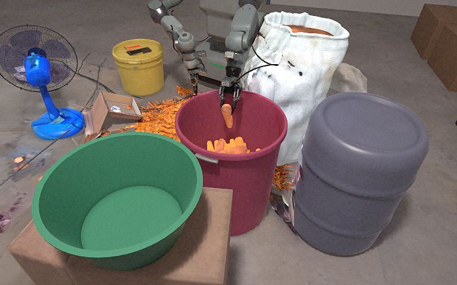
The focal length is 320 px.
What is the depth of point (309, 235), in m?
1.373
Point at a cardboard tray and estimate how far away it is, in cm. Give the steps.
Position in the image: (97, 111)
Edge pixels: (84, 121), (134, 99)
Size in pixels = sqrt((134 - 84)^2 + (121 - 99)^2) = 55 px
Actual size: about 35.2 cm
Distance = focal length * actual size / size in pixels = 320 * 35.2 / 55 = 204.8 cm
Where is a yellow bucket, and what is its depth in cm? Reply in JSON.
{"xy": [134, 73], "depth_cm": 217.9}
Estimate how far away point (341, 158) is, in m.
1.056
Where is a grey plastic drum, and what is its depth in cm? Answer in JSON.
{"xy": [372, 143], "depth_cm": 106.7}
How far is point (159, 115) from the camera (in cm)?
213.1
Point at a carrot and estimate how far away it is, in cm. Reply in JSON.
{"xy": [229, 123], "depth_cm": 139.7}
